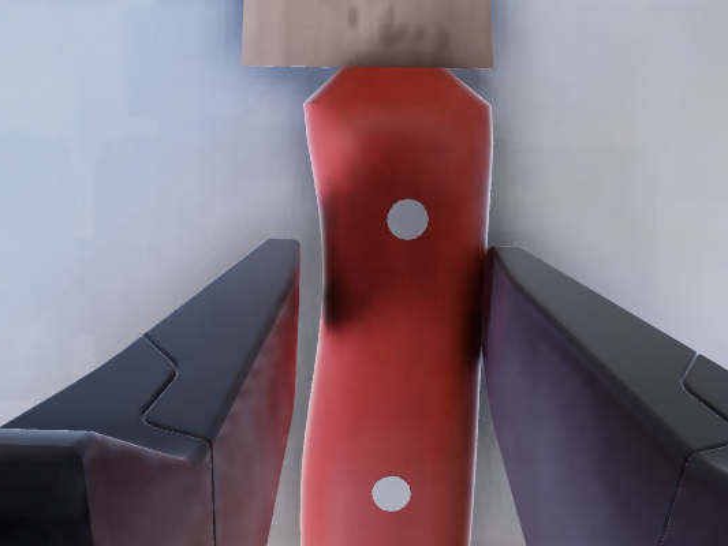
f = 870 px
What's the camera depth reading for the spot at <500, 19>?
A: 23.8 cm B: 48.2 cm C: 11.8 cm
C
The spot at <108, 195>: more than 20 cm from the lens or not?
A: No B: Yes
A
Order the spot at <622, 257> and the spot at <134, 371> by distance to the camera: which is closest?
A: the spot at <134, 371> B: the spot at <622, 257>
A
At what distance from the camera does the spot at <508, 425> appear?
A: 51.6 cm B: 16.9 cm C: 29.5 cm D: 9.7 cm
D
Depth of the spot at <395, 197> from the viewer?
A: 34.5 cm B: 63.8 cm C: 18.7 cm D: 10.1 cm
D
